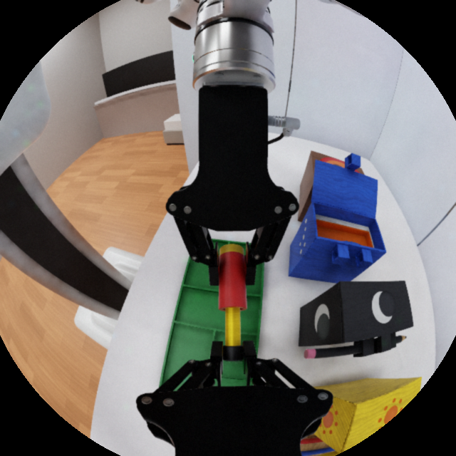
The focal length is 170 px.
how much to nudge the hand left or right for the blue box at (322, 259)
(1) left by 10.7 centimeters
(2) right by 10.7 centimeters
2
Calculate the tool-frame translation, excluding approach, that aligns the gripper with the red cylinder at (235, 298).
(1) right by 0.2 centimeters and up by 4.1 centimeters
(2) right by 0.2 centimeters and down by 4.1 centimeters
1
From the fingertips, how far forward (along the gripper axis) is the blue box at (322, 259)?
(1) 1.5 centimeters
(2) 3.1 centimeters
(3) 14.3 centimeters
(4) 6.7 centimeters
4
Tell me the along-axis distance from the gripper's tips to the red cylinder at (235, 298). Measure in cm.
1.1 centimeters.
